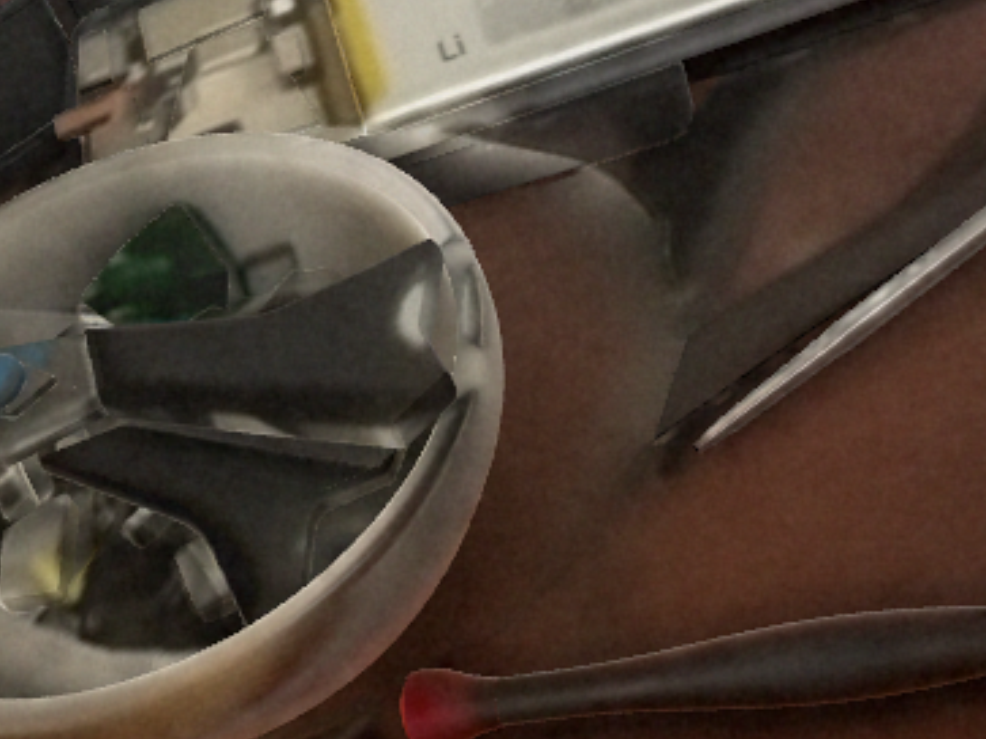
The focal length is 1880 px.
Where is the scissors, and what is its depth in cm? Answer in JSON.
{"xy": [251, 427], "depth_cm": 25.3}
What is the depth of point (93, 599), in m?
0.270
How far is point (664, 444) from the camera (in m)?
0.281
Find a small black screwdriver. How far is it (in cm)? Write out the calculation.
Location: (669, 680)
Endpoints: (822, 617), (832, 703)
Size in the image = √((832 - 822)² + (703 - 617)²) = 87 px
Actual size ≈ 1.1 cm
Depth = focal length · actual size / size in the image = 1880 · 1.1 / 87 = 23.8 cm
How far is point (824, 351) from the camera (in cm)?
27.8
